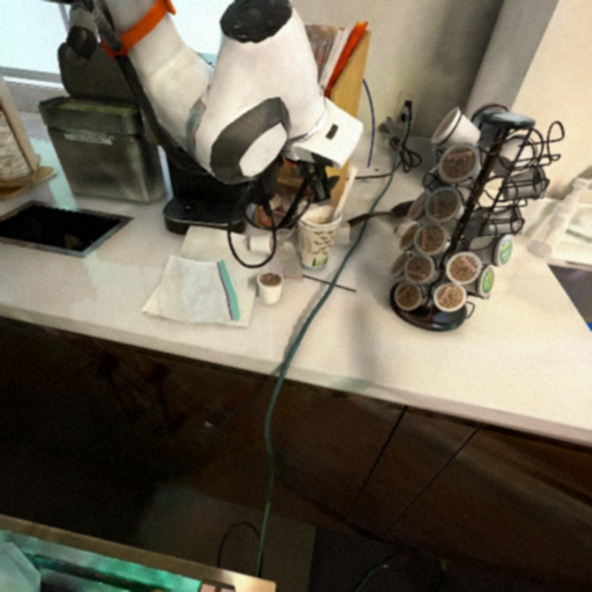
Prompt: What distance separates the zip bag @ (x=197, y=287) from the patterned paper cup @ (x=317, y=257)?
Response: 25 cm

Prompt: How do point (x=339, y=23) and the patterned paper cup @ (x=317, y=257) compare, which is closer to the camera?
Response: The patterned paper cup @ (x=317, y=257)

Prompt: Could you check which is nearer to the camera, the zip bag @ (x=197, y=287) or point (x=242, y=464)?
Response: The zip bag @ (x=197, y=287)

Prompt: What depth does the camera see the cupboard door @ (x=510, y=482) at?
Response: 63 cm

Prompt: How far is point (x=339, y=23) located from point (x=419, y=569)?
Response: 174 cm

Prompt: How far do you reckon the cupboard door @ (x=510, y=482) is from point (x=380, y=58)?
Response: 124 cm

